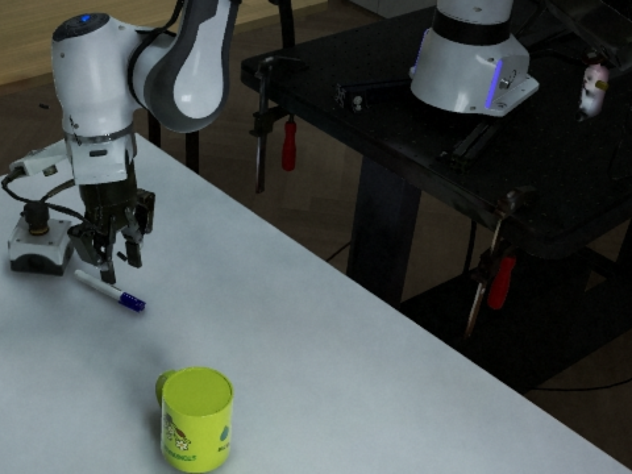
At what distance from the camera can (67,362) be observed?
119.9 cm

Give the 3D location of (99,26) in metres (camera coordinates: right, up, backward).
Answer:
(-0.252, 0.245, -1.033)

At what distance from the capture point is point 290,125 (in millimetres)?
1594

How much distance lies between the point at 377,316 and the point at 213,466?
38.5 cm

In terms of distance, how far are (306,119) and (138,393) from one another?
555 millimetres

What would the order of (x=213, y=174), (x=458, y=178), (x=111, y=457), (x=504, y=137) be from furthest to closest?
(x=213, y=174) → (x=504, y=137) → (x=458, y=178) → (x=111, y=457)

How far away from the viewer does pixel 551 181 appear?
1.323 m

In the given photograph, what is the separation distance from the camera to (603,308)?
247.2 centimetres

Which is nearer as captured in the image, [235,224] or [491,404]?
[491,404]

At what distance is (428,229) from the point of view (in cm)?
288.1

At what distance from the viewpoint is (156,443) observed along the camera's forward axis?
1101 millimetres

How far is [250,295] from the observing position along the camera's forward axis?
4.462ft

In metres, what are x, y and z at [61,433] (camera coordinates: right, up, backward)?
(-0.316, -0.244, -1.096)

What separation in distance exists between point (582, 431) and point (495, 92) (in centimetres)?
113.2

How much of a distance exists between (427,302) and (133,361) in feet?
2.706

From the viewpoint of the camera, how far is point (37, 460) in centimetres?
105.8

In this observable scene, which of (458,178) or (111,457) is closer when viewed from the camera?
(111,457)
